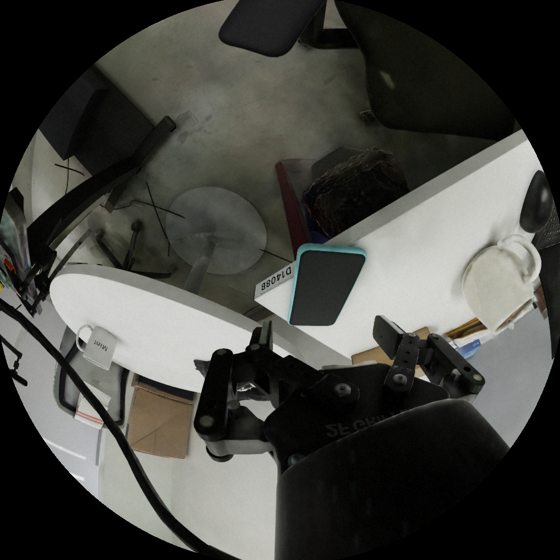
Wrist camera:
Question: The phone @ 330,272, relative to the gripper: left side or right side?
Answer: Right.

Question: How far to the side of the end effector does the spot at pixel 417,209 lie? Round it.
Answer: Right: 9 cm.

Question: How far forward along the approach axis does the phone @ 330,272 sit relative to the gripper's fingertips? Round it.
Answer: 4 cm.

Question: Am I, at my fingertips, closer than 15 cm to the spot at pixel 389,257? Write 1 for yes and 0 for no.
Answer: 1

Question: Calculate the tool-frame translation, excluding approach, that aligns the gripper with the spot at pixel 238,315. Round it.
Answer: Left: 10 cm; down: 5 cm.

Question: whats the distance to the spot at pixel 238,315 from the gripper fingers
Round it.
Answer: 18 cm.

